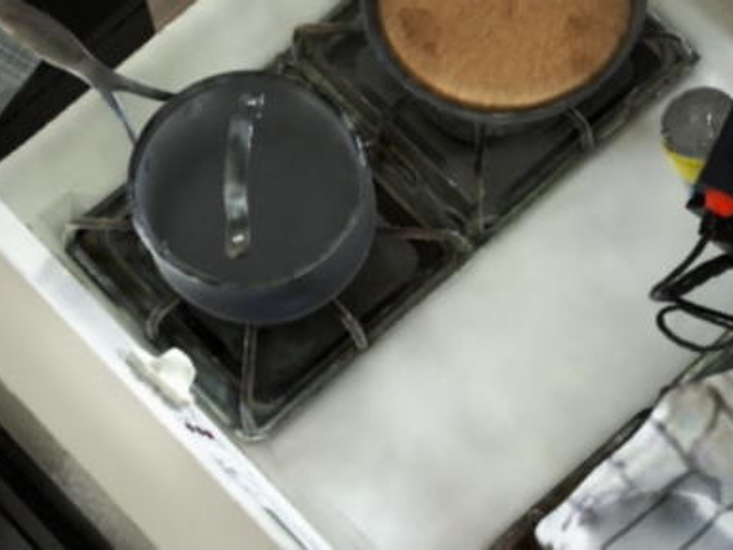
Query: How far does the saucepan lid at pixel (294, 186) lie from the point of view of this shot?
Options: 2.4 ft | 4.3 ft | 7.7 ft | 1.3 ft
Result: 7.7 ft
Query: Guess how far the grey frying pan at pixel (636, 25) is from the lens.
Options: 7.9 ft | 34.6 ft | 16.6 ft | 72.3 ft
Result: 7.9 ft
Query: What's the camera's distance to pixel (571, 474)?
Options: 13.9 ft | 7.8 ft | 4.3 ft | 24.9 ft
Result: 7.8 ft
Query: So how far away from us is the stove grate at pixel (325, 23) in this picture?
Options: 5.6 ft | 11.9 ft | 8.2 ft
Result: 8.2 ft
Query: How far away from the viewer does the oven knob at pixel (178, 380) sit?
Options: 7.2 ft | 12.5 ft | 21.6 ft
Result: 7.2 ft
